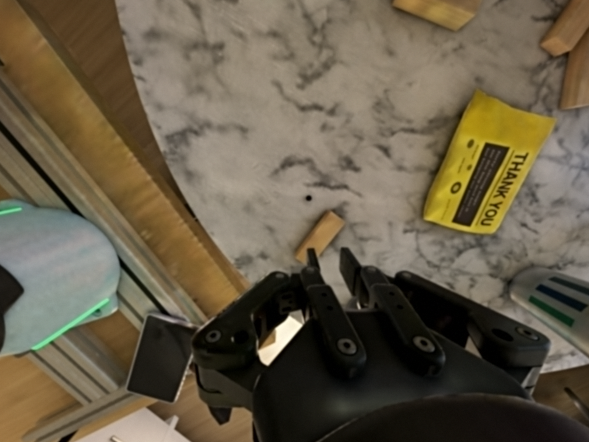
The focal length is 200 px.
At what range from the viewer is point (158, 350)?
30.2cm

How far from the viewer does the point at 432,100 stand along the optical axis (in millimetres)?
230

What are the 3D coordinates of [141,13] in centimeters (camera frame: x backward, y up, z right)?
(-20.6, 21.5, -15.8)

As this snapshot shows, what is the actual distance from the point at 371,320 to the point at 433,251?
0.832ft

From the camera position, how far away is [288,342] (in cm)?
7.5

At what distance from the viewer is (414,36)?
214 mm

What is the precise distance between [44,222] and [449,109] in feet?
1.598

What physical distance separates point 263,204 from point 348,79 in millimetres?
174

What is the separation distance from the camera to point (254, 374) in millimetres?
68

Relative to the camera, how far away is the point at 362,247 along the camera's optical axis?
0.907 feet

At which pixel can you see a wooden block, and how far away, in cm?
[333,222], 25.1 cm

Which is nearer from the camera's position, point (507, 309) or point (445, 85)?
point (445, 85)

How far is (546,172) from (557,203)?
49 mm

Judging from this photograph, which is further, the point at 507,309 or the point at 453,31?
the point at 507,309

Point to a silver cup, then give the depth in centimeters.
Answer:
(568, 301), 22.9 centimeters

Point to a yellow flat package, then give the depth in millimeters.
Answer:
[482, 147], 226 millimeters

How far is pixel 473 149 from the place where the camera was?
0.227 meters

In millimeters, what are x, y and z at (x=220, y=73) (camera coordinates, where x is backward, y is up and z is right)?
(-221, 164, -81)

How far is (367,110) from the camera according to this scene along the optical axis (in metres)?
0.232

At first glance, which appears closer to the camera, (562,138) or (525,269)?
(562,138)

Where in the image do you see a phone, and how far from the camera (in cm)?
(161, 351), 30.3 cm
